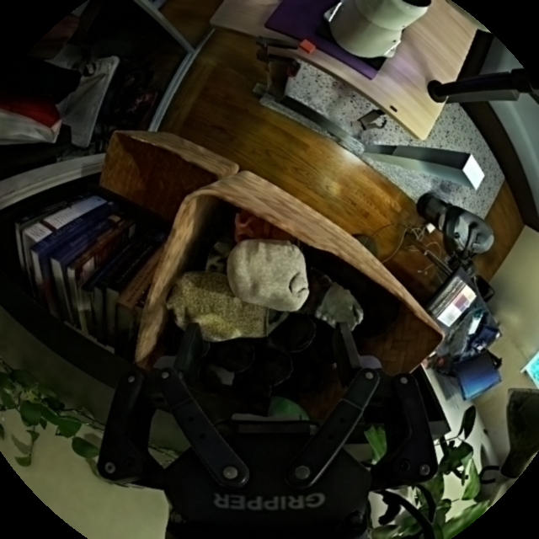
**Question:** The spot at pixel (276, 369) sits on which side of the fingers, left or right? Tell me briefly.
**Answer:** Right, no doubt.

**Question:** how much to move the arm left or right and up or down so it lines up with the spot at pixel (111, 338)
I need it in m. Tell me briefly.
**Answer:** Slide 0.299 m to the left and 0.178 m down.

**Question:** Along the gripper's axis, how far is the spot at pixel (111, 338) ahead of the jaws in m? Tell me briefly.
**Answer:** The spot at pixel (111, 338): 0.113 m.

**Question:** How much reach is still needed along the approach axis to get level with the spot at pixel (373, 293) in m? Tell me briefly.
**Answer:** Estimated 0.149 m.

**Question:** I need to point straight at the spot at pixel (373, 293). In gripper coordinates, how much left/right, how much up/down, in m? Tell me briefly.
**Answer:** Shift 0.165 m to the right and 0.092 m down.

